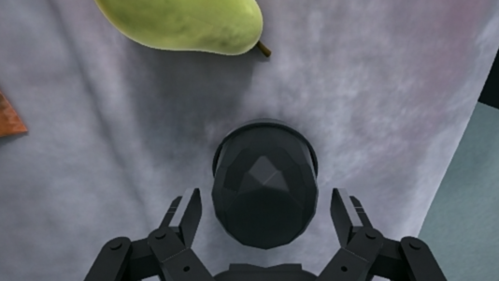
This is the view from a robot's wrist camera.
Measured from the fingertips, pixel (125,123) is 0.119 meters away.
